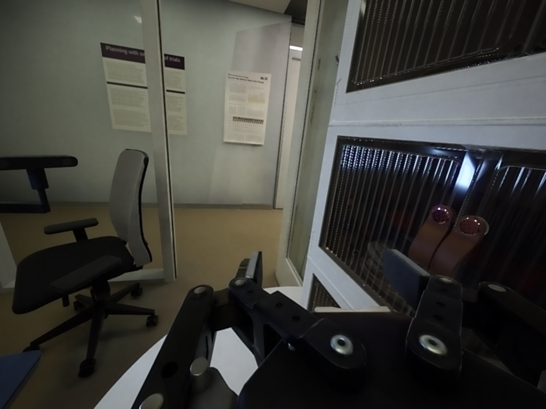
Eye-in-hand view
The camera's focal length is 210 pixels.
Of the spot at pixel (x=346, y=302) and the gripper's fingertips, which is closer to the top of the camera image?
The gripper's fingertips
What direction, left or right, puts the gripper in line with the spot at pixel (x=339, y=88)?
Right
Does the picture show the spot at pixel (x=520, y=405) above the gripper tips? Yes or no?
No
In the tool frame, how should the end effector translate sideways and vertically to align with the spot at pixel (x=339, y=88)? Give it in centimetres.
Right: 6.9 centimetres; up: 18.7 centimetres
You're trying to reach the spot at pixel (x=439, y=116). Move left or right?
Right
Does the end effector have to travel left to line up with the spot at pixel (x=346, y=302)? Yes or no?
No
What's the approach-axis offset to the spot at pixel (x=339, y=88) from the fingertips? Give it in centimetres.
Around 21.0 centimetres
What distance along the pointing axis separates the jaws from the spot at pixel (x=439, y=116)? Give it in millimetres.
Around 58 millimetres
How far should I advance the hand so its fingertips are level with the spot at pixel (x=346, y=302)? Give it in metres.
Around 0.142 metres
